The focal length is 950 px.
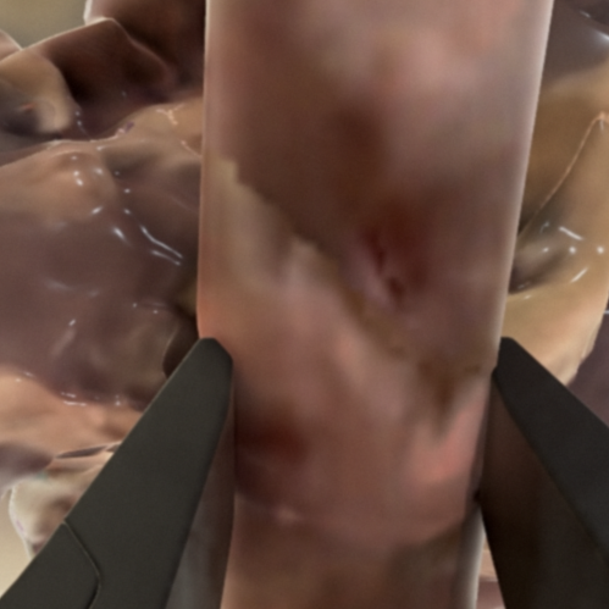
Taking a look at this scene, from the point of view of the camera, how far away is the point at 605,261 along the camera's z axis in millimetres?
166

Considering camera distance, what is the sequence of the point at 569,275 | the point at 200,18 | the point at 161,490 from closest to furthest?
the point at 161,490 → the point at 569,275 → the point at 200,18

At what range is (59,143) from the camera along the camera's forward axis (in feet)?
0.574

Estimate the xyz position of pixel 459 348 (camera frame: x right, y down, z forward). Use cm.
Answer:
(1.6, 0.4, 9.7)

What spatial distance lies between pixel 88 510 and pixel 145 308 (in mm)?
93

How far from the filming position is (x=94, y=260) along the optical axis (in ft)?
0.558

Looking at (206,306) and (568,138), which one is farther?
(568,138)

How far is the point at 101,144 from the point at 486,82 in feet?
0.345

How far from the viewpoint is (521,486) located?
0.094m

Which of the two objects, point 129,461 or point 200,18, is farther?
point 200,18

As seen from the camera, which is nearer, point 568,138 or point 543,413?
point 543,413

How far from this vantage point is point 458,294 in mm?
95

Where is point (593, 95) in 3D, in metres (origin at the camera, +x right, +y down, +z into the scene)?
(0.049, -0.036, 0.163)

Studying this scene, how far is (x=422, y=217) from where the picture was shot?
9.1 cm

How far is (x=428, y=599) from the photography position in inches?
4.30

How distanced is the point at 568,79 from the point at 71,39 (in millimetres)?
94

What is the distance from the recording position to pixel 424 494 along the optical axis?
0.339 ft

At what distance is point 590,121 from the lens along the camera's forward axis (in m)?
0.163

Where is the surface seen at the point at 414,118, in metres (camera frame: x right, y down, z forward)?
(0.010, -0.017, 0.087)

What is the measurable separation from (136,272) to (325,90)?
0.301ft

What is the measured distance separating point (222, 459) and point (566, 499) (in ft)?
0.106

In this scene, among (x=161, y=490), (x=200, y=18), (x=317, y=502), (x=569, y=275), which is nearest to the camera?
(x=161, y=490)
